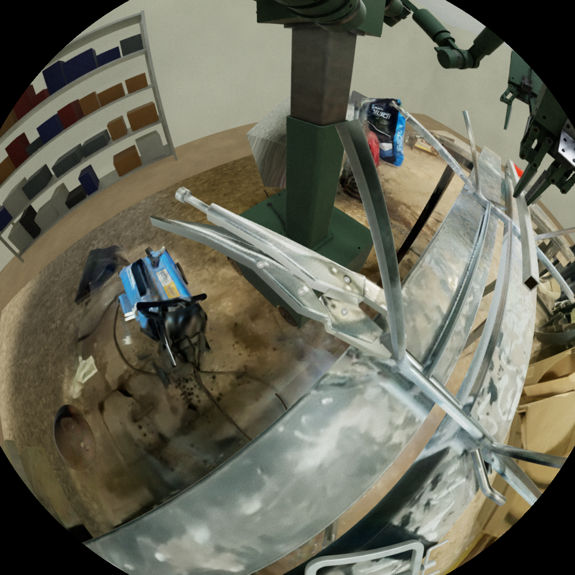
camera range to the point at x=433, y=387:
0.14 metres
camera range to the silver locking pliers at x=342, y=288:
0.16 metres
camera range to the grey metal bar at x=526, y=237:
0.13 metres
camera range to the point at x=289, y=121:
0.55 metres
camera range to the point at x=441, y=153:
0.29 metres
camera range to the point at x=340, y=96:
0.45 metres
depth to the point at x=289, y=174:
0.72 metres
